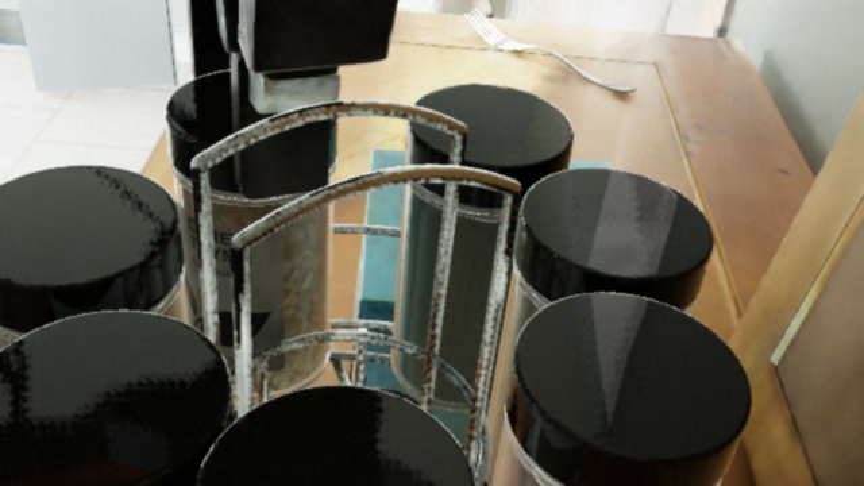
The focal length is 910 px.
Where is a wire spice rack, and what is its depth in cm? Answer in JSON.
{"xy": [284, 215], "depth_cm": 15.8}
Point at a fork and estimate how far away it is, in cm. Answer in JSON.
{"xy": [508, 45], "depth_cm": 82.7}
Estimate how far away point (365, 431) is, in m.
0.15
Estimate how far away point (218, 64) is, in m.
0.25
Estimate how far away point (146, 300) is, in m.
0.18
